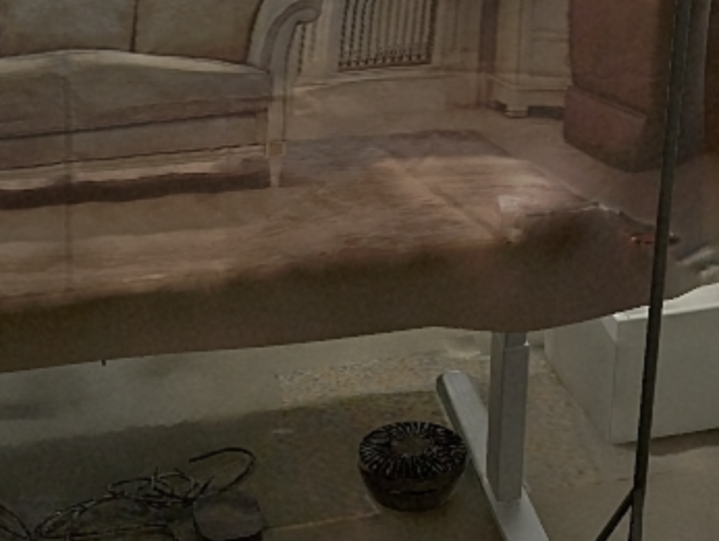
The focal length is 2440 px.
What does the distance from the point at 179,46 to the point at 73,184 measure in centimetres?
26.2

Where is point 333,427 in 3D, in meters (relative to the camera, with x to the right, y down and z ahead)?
(-0.050, 0.303, 4.725)

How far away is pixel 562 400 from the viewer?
4.792 meters

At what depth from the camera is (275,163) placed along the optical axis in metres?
3.613

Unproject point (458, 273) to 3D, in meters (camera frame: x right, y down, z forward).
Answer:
(0.152, 0.005, 3.746)

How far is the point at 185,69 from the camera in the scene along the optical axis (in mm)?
3481

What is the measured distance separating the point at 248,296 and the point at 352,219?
196mm

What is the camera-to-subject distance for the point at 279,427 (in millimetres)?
4724

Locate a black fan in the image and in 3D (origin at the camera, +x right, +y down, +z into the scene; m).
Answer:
[391, 452], at (0.060, 0.337, 4.529)

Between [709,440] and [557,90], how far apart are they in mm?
1278

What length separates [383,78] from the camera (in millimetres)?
3587

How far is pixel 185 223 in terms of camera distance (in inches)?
142.01

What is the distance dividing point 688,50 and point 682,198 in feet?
0.950

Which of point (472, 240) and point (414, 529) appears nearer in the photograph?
point (472, 240)

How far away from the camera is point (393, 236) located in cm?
369.7

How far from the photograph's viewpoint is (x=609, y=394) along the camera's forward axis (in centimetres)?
461.8

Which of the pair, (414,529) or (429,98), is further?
(414,529)
